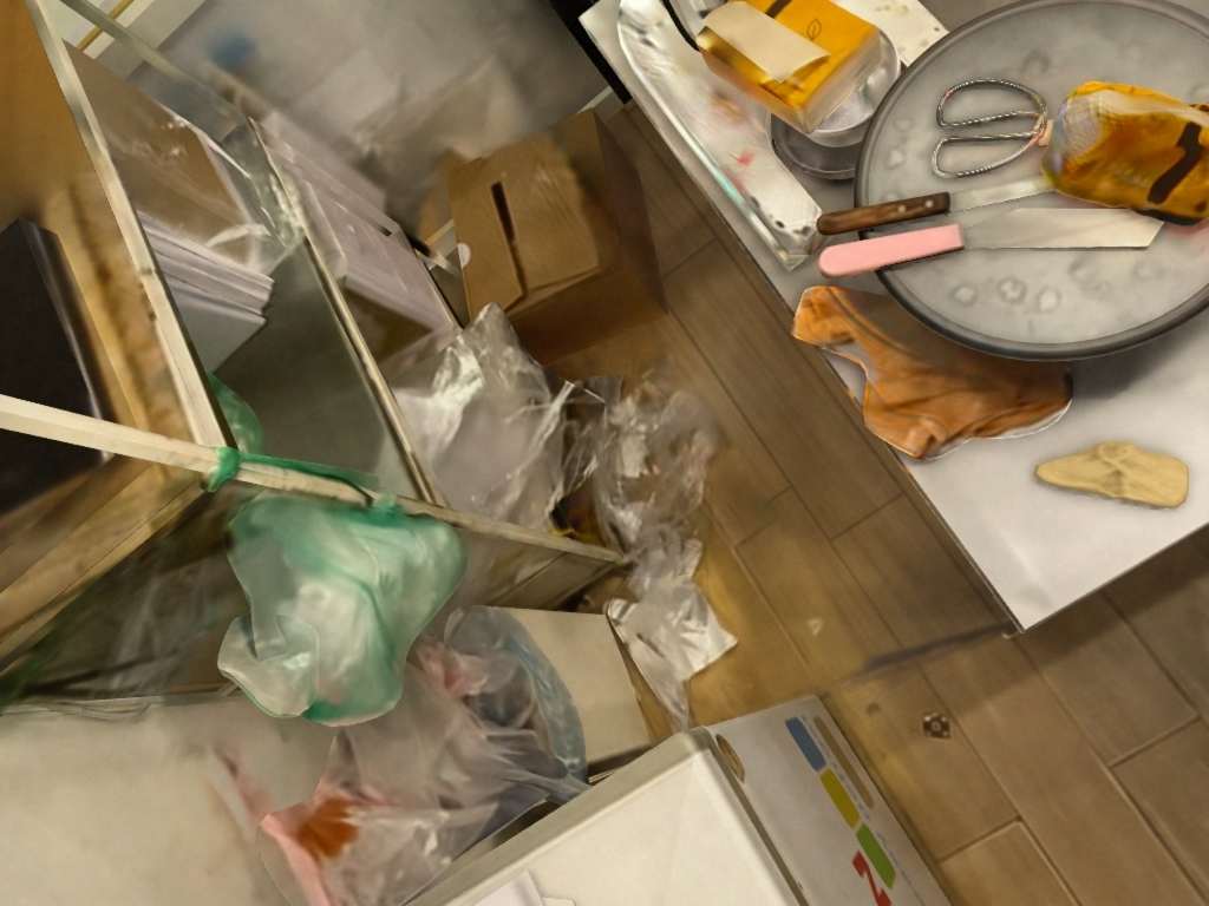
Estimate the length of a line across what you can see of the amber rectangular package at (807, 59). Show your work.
Physical size ≈ 13.8 cm
Edges: (726, 3), (854, 91)
Size in the image = √((854 − 726)² + (91 − 3)²) = 155 px
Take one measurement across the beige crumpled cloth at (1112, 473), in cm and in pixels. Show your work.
Physical size ≈ 4.8 cm
Edges: (1108, 496), (1119, 441)
Size in the image = √((1119 − 1108)² + (496 − 441)²) = 56 px
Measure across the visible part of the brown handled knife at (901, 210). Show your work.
Physical size ≈ 18.0 cm
Edges: (816, 226), (1049, 183)
Size in the image = √((1049 − 816)² + (226 − 183)²) = 237 px
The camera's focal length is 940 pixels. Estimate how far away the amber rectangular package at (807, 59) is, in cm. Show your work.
Depth = focal length × physical size ÷ size in the image = 940 × 13.8 ÷ 155 = 83.7 cm
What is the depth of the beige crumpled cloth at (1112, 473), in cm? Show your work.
Depth = focal length × physical size ÷ size in the image = 940 × 4.8 ÷ 56 = 80.6 cm
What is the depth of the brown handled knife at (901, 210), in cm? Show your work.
Depth = focal length × physical size ÷ size in the image = 940 × 18.0 ÷ 237 = 71.4 cm
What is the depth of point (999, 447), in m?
0.831
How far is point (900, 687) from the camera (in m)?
1.572
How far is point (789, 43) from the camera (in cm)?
79.9
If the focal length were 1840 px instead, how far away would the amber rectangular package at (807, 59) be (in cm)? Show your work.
Depth = focal length × physical size ÷ size in the image = 1840 × 13.8 ÷ 155 = 163.8 cm
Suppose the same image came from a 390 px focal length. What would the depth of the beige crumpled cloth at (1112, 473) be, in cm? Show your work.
Depth = focal length × physical size ÷ size in the image = 390 × 4.8 ÷ 56 = 33.4 cm
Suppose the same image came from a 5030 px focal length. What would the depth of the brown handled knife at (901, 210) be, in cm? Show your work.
Depth = focal length × physical size ÷ size in the image = 5030 × 18.0 ÷ 237 = 382.0 cm
